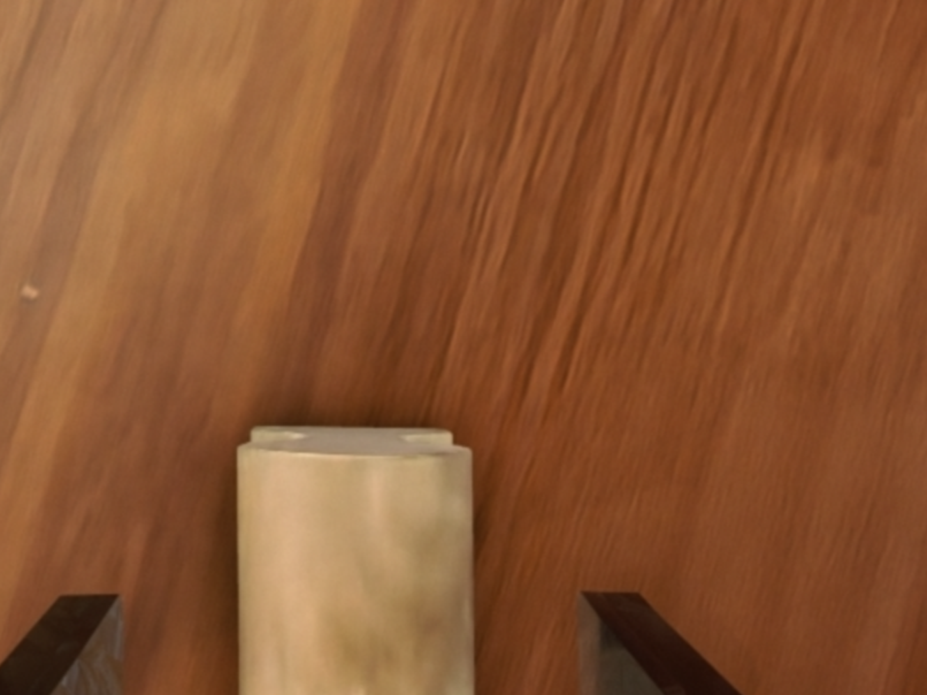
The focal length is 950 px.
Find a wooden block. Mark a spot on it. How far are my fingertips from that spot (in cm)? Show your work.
Where the fingertips would meet: pixel (348, 661), depth ≈ 12.0 cm
Wooden block: pixel (391, 527), depth ≈ 12.1 cm
Ahead = object depth - fingertip depth = 12.1 - 12.0 = 0.1 cm
Right of the fingertips ≈ 0.6 cm
Down from the fingertips ≈ -1.7 cm
Distance = √(ahead² + right² + down²) = √(0.1² + 0.6² + (-1.7)²) = 1.8 cm
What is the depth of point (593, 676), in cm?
10.8
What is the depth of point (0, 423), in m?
0.15
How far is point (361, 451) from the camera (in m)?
0.12
